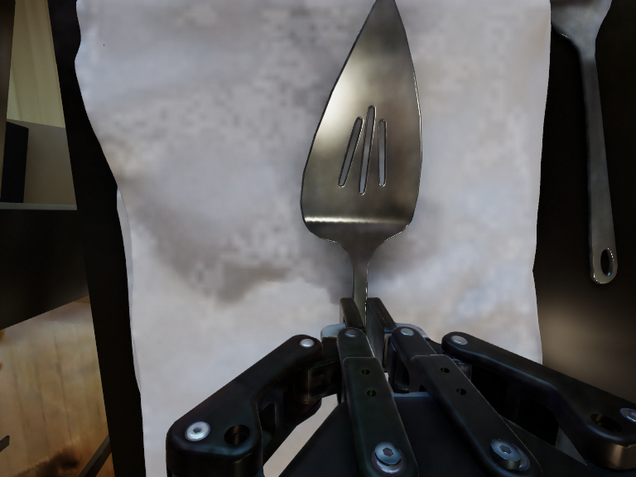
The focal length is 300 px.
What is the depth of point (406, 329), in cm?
12.7
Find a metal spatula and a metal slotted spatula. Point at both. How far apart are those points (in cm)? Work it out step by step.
Metal spatula: at (577, 21), depth ~ 19.3 cm
Metal slotted spatula: at (375, 70), depth ~ 12.8 cm
Difference in the image plane ~ 15.8 cm
Depth difference = 19.3 - 12.8 = 6.5 cm
Straight-line distance = sqrt(difference in the image plane**2 + depth difference**2) = sqrt(15.8**2 + 6.5**2) = 17.1 cm
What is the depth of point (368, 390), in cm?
8.2
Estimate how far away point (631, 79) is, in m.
0.20
